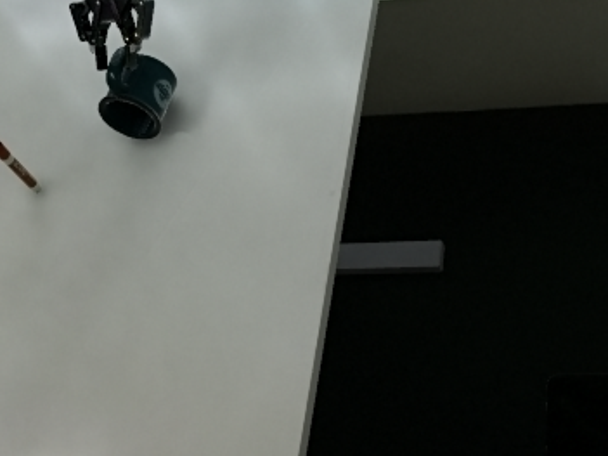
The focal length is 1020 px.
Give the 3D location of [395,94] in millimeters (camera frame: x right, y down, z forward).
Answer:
(207, -301, 2309)

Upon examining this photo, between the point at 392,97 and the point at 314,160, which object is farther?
the point at 392,97

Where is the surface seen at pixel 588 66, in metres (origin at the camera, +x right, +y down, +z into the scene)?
(0.585, -0.332, 2.120)

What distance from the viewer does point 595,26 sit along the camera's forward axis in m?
2.013

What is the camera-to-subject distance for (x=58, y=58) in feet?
5.862

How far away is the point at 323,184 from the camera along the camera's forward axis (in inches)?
57.00

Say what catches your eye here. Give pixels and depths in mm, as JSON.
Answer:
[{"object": "dark teal mug", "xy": [149, 94], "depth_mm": 1549}]

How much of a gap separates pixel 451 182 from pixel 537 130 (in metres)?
0.229

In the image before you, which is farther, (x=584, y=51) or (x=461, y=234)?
(x=461, y=234)

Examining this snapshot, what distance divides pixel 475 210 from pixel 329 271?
1037mm

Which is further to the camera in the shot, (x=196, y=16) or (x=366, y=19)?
(x=196, y=16)

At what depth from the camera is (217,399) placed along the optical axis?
1320mm

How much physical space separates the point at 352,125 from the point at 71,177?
468mm

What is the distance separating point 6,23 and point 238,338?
887mm

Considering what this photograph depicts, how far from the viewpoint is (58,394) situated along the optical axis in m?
1.407

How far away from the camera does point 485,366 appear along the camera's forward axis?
2.134 metres

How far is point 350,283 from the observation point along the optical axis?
2347 mm

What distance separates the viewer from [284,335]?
1.338 metres
